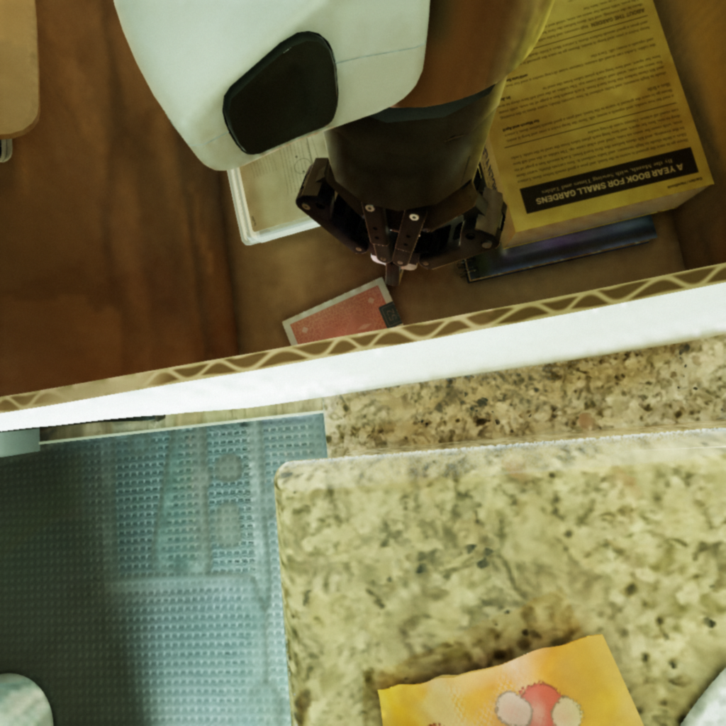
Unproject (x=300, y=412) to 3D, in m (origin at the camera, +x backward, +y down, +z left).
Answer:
(-1.165, 0.166, 0.206)

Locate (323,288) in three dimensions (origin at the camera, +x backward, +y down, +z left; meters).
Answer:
(-0.314, -0.067, 0.035)

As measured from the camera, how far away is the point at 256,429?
3.874ft

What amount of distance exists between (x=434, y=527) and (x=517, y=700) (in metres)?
0.07

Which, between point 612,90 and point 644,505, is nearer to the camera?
point 644,505

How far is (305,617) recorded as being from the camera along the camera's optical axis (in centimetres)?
18.4

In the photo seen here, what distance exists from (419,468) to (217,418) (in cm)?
114.8

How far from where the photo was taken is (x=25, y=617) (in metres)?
1.21

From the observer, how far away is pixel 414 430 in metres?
0.30

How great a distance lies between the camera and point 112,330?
0.582 feet

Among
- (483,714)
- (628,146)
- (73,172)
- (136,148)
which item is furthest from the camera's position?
(628,146)

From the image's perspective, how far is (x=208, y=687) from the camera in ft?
3.71

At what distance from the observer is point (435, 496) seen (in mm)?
182

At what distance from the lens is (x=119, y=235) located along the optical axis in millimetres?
197

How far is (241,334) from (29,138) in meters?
0.18

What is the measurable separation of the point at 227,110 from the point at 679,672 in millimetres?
286

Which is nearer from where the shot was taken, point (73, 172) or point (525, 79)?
point (73, 172)
